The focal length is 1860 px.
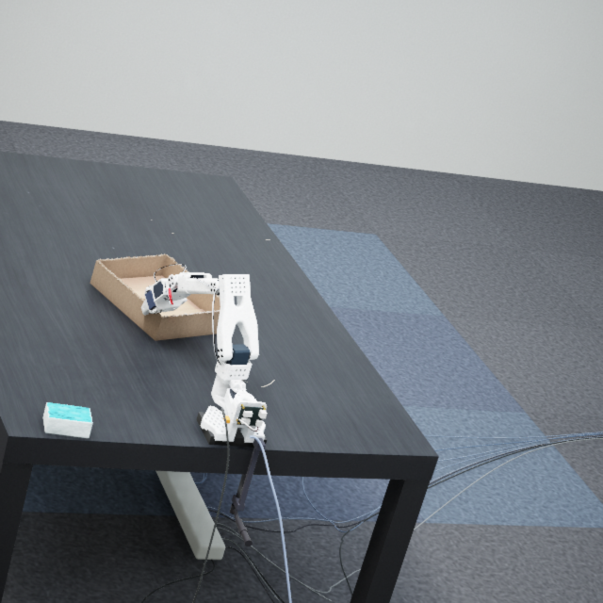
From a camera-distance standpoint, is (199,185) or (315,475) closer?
(315,475)

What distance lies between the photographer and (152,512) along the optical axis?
145.38 inches

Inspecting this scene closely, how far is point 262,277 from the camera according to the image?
3.734 metres

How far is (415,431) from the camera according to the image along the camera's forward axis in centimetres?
329.8

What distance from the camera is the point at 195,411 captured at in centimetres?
315.2

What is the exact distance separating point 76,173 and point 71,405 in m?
1.081

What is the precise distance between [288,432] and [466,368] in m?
1.589

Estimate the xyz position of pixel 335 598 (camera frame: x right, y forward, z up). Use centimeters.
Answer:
(6.6, 358.2, -57.3)

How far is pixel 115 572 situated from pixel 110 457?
0.535 metres

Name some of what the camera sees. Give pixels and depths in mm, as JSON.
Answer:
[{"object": "cyan block", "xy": [74, 425], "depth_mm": 2958}]

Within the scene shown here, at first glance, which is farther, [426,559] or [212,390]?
[426,559]

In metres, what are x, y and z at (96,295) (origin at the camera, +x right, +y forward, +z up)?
(-0.382, 3.460, 0.011)

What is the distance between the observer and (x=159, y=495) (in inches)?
147.96

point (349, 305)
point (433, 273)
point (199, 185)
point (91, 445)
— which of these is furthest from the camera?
point (433, 273)

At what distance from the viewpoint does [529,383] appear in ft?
15.456

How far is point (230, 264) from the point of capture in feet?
12.311

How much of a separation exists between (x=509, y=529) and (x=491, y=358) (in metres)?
0.858

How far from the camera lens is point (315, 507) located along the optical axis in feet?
12.714
